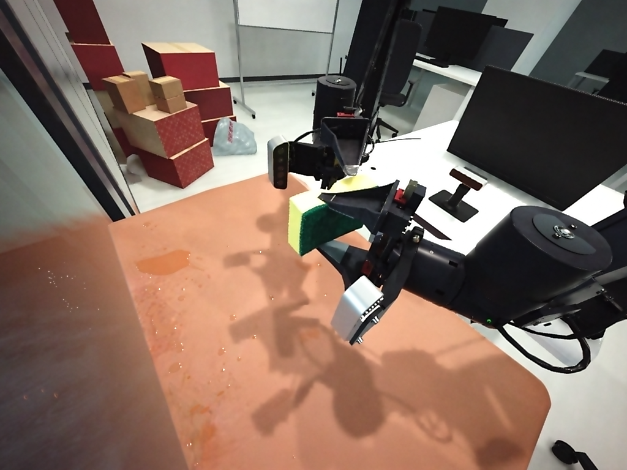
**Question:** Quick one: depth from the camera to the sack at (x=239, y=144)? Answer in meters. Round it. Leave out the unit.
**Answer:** 1.95

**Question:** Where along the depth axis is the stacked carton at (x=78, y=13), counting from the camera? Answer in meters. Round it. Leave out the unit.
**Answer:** 1.14

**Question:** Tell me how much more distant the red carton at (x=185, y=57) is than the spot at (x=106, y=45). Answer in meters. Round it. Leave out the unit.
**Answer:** 0.29

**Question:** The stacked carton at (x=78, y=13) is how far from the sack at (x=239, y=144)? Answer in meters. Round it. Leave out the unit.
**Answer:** 1.04

